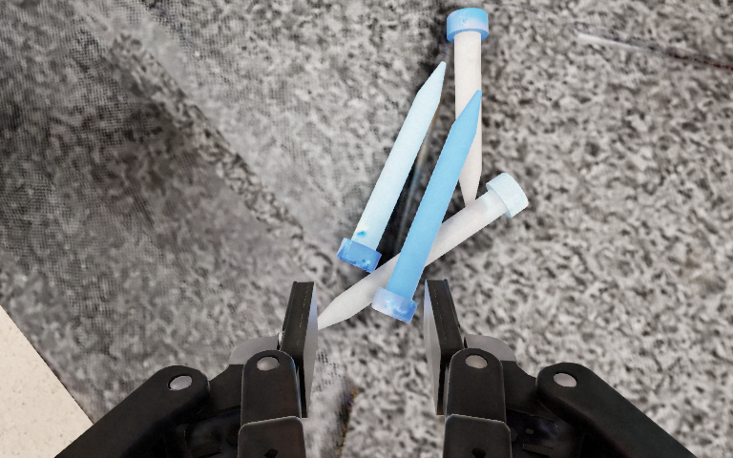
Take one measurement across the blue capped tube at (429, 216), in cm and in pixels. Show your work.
True span ≈ 12.5 cm
Edge pixels: (390, 315), (480, 90)
Span in pixels = sqrt((480 - 390)^2 + (315 - 90)^2) = 242 px
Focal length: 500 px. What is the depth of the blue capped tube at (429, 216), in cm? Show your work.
Distance from the camera = focal length * true span / span in pixels = 500 * 12.5 / 242 = 25.8 cm
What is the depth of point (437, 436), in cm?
26.7
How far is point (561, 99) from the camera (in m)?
0.276
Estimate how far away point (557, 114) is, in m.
0.276
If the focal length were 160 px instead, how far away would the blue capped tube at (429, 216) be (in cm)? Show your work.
Distance from the camera = focal length * true span / span in pixels = 160 * 12.5 / 242 = 8.3 cm
